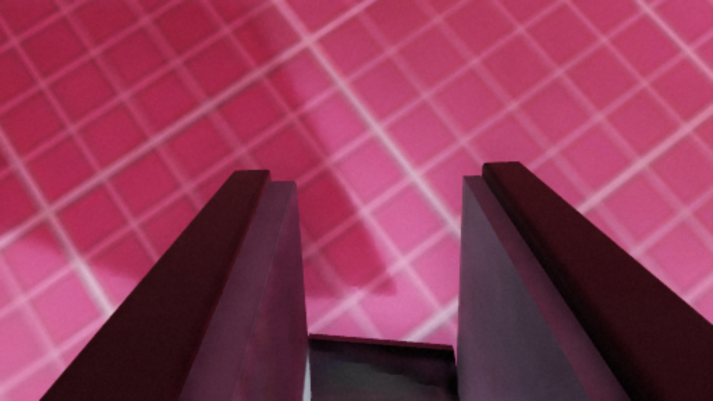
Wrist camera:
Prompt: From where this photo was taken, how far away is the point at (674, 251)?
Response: Maybe 9.0 centimetres.

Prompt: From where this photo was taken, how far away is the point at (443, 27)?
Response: Maybe 10.0 centimetres.

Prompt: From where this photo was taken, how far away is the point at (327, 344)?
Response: Maybe 7.1 centimetres.

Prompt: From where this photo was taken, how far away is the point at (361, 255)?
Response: Maybe 9.0 centimetres.

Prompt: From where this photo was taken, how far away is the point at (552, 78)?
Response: Maybe 9.7 centimetres.

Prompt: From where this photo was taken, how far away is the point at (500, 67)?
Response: Maybe 9.8 centimetres.

